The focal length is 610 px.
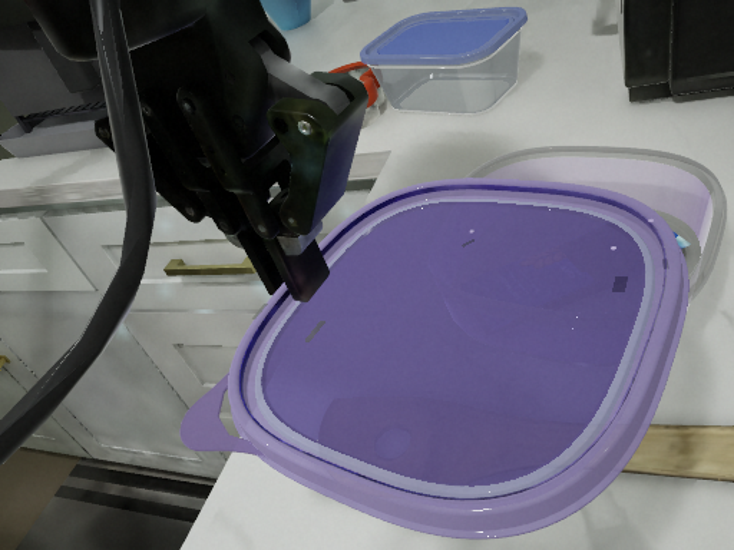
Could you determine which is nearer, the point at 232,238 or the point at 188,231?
the point at 232,238

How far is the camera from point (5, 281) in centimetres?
104.0

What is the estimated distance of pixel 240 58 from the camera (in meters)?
0.190

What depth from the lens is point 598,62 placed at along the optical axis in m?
0.610

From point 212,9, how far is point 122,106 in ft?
0.342

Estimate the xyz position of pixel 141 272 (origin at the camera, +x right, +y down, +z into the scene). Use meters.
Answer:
(-0.038, 0.000, 0.101)

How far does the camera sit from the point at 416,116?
25.04 inches

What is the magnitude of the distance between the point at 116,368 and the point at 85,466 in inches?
27.51

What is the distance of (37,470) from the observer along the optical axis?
1.724 m

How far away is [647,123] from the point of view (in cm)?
50.0

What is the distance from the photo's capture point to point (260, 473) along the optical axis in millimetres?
343

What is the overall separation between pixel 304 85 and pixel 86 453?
5.095 ft

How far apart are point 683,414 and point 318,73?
237mm

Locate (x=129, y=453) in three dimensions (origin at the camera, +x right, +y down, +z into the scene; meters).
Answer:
(-0.553, 0.416, 1.414)

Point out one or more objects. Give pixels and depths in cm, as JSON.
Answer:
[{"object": "blue lidded container", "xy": [447, 98], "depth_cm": 59.8}, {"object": "blue lid", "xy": [412, 39], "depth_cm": 63.4}, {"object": "purple container lid", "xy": [493, 357], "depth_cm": 21.8}]

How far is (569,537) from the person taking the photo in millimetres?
268

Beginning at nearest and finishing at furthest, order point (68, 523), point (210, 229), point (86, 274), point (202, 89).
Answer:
point (202, 89), point (210, 229), point (86, 274), point (68, 523)

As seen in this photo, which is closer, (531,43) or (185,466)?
(531,43)
